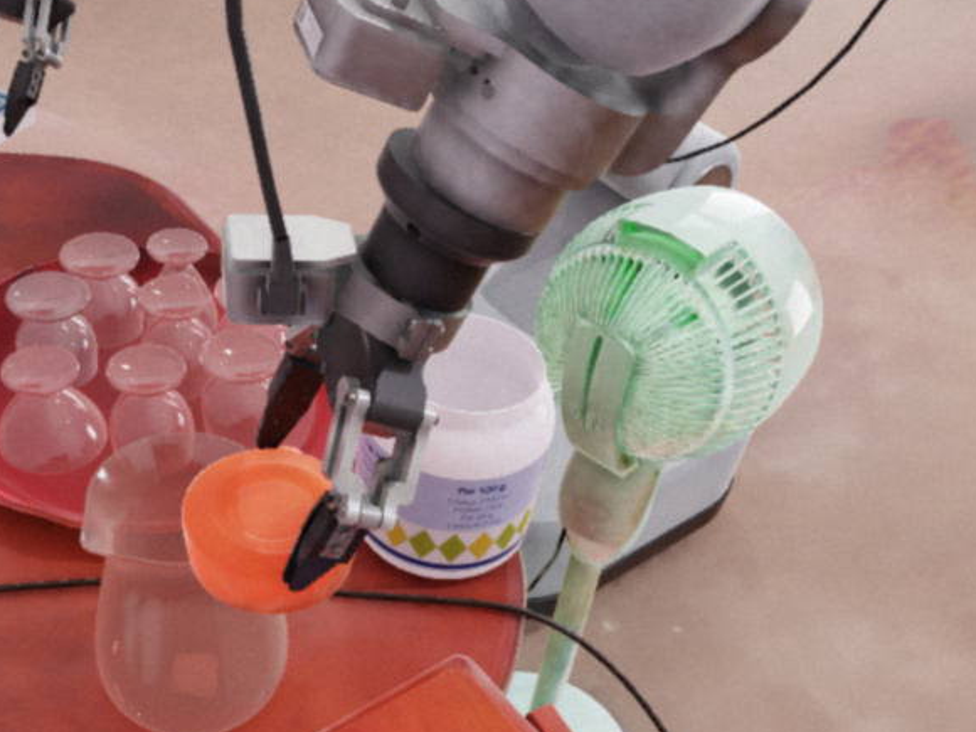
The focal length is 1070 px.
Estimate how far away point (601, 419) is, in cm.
98.2
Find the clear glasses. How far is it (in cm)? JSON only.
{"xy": [53, 436], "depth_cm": 82.9}
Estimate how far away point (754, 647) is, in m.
1.662
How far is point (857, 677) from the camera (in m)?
1.636
